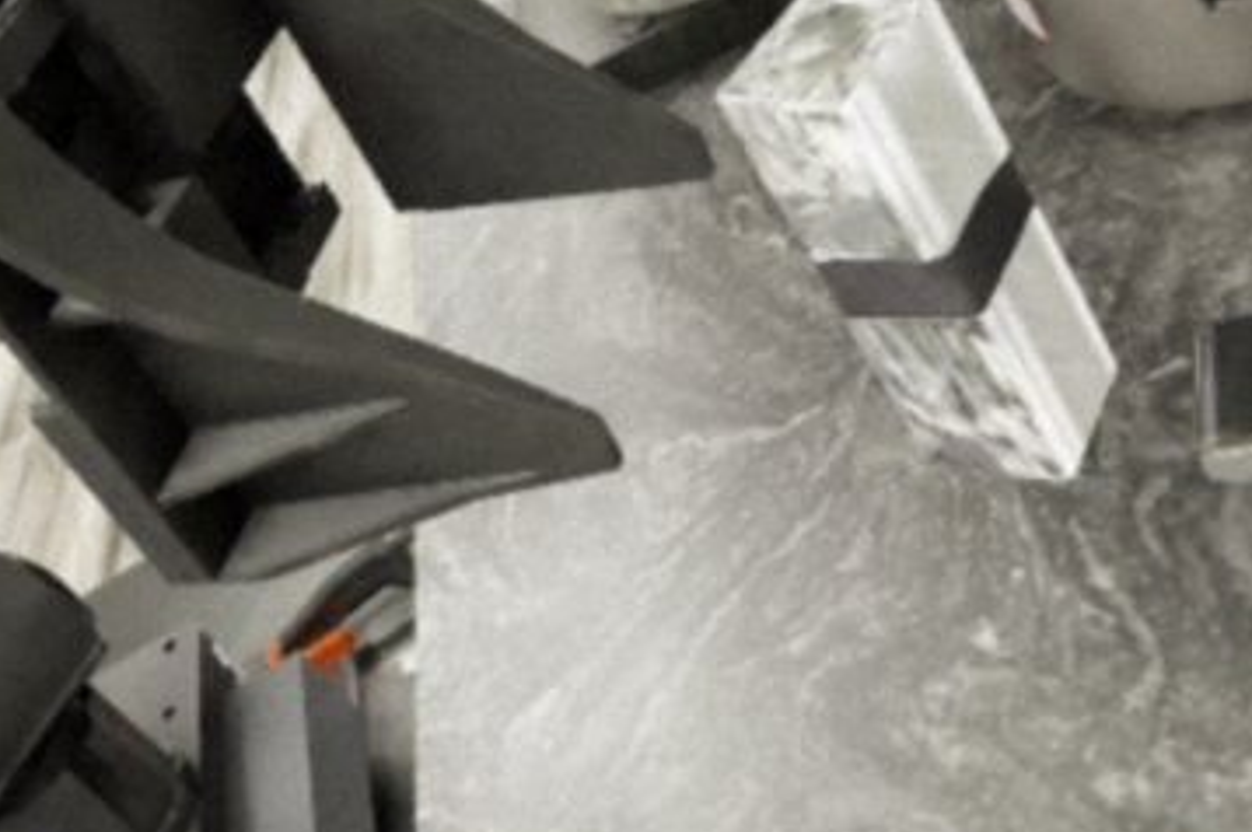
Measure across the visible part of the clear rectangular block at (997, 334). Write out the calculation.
Physical span: about 6.2 cm
Endpoints: (888, 389), (1080, 293)
Span in pixels = sqrt((1080 - 888)^2 + (389 - 293)^2) = 215 px
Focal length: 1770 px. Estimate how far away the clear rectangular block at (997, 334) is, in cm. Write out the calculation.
Depth = focal length * physical span / span in pixels = 1770 * 6.2 / 215 = 51.0 cm
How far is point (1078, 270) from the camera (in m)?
0.579
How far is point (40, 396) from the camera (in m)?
0.296
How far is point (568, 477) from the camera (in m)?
0.304
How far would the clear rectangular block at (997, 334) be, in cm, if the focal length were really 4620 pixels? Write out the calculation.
Depth = focal length * physical span / span in pixels = 4620 * 6.2 / 215 = 133.2 cm
